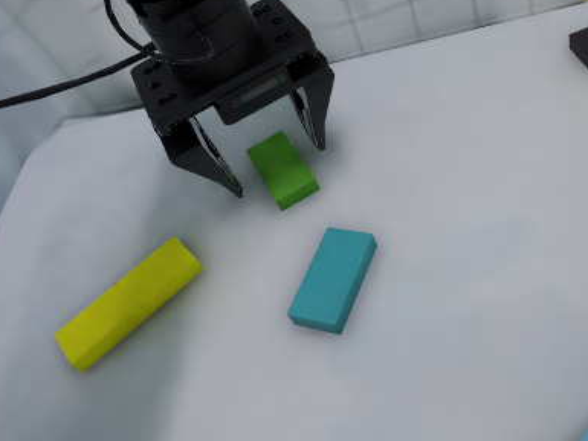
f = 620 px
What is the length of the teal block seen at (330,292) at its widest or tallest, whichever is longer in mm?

63 mm

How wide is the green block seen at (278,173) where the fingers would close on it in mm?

31 mm

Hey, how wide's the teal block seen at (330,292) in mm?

33 mm

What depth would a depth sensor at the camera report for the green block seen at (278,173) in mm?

428 mm

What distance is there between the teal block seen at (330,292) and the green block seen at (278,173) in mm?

110 mm

